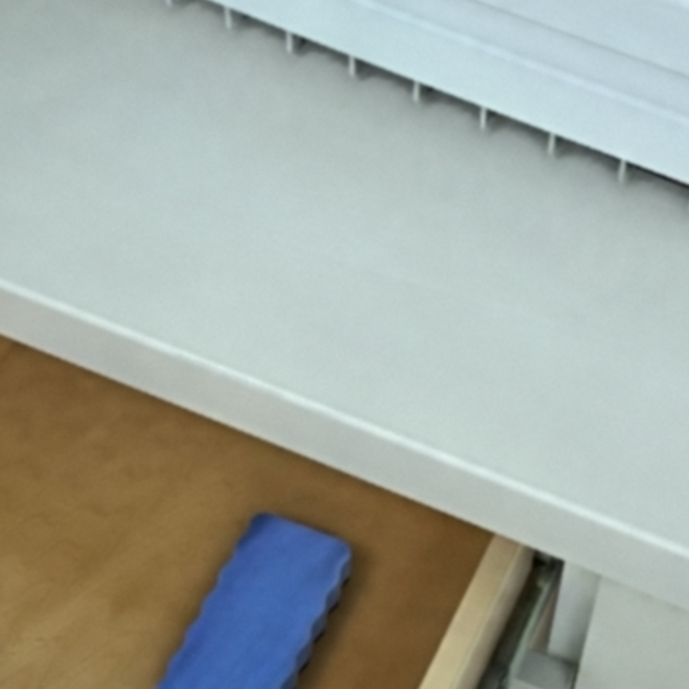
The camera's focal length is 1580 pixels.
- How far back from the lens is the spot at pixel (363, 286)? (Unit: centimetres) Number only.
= 67.6
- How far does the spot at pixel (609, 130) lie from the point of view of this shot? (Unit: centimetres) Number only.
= 66.5
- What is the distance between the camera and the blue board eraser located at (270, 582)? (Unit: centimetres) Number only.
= 75.1
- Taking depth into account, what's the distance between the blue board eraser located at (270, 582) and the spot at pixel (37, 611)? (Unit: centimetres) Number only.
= 11.2
